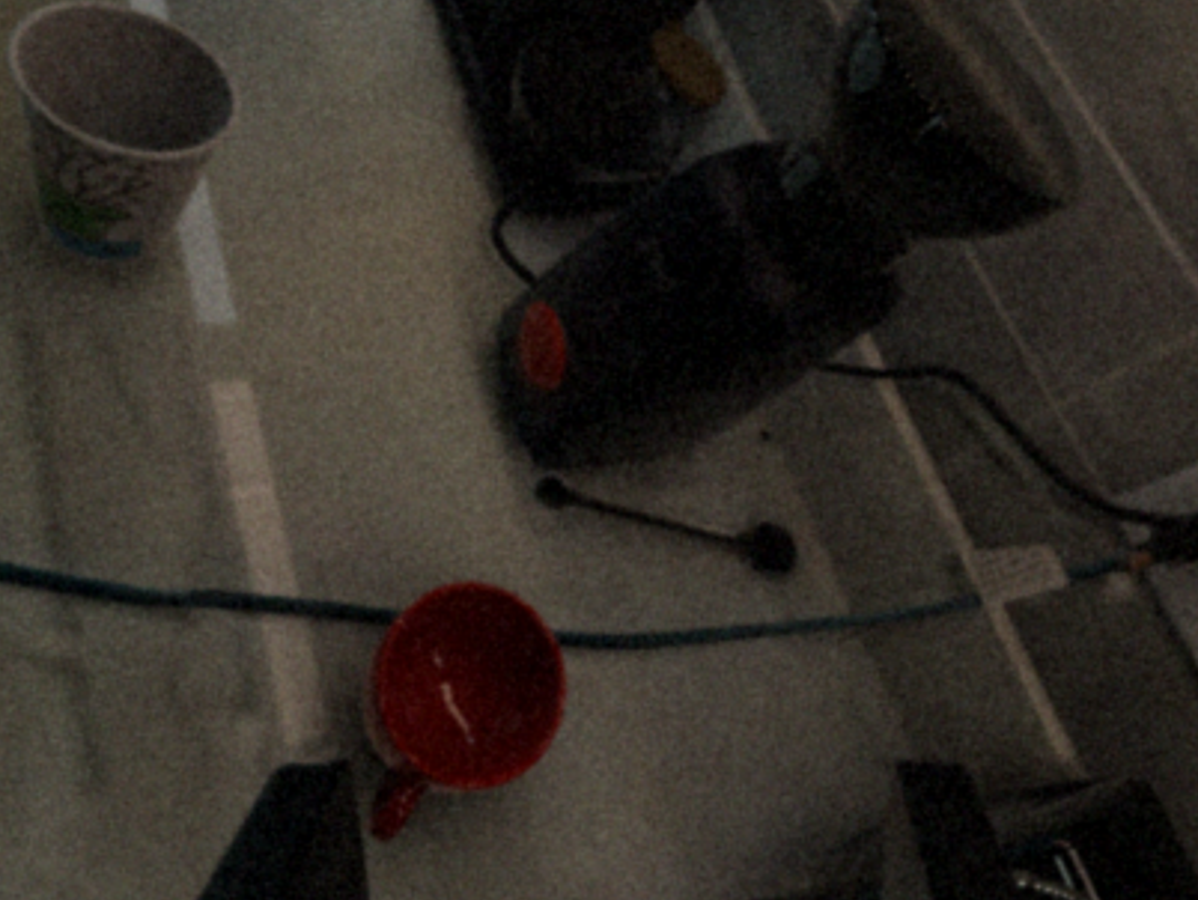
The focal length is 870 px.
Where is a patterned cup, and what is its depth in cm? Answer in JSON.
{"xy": [75, 64], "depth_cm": 41.2}
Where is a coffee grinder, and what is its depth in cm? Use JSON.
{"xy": [698, 236], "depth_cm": 46.7}
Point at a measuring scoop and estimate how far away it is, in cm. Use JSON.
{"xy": [549, 487], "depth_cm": 52.8}
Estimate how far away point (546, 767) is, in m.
0.462
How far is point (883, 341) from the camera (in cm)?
62.9
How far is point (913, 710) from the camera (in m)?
0.610
